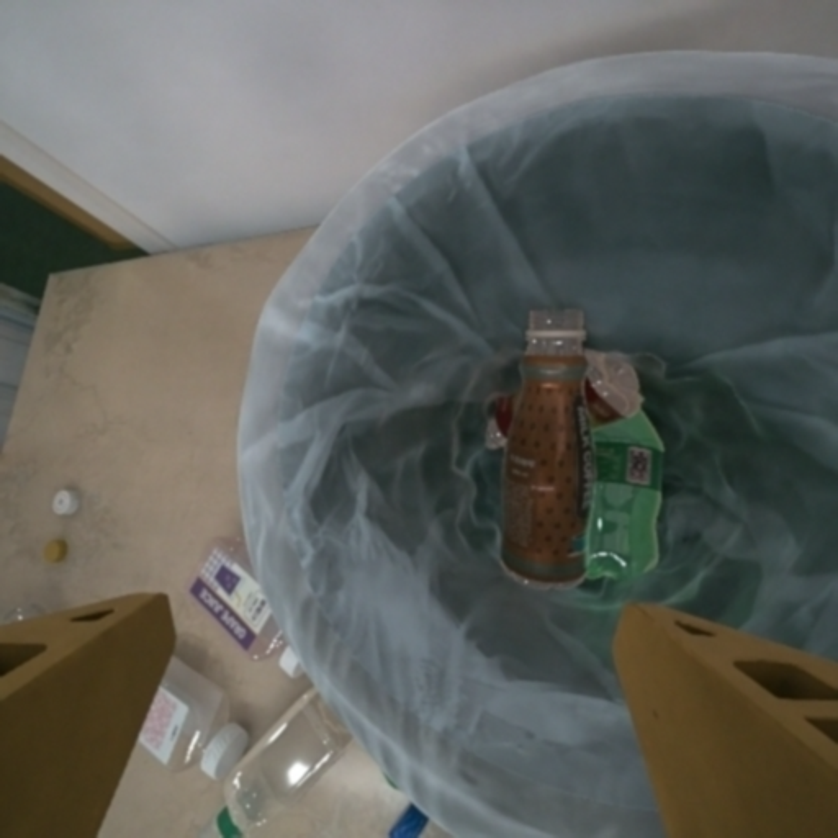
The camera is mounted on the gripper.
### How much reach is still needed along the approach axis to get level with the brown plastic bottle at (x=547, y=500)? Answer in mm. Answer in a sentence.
Measured along the approach axis, the fingertips are short of the brown plastic bottle at (x=547, y=500) by 160 mm.

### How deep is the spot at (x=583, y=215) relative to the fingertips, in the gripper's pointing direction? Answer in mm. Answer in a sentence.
Looking down the gripper's axis, the fingertips are behind the spot at (x=583, y=215) by 157 mm.

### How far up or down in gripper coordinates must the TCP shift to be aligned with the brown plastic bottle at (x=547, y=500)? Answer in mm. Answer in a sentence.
For the arm to point straight at the brown plastic bottle at (x=547, y=500), its up/down shift in the end effector's frame is 73 mm down.

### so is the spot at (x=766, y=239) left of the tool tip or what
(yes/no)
no

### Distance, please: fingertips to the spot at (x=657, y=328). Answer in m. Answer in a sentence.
The spot at (x=657, y=328) lies roughly 0.244 m from the fingertips.

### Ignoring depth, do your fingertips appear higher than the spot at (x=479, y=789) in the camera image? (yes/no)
Yes.

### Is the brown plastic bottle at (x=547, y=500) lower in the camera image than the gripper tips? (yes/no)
No.

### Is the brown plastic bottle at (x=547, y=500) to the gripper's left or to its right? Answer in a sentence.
Relative to the end effector, the brown plastic bottle at (x=547, y=500) falls on the right.

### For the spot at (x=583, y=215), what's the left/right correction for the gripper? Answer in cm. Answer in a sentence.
The off-center distance of the spot at (x=583, y=215) from the gripper centerline is 8.1 cm to the right.

